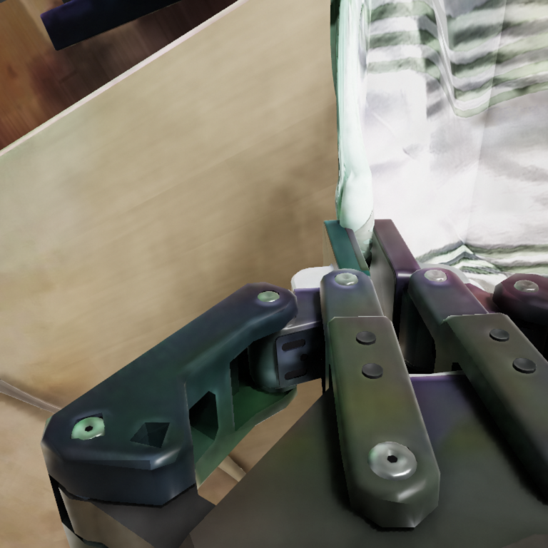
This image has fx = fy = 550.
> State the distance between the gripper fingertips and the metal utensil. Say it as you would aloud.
Thirty-five centimetres.
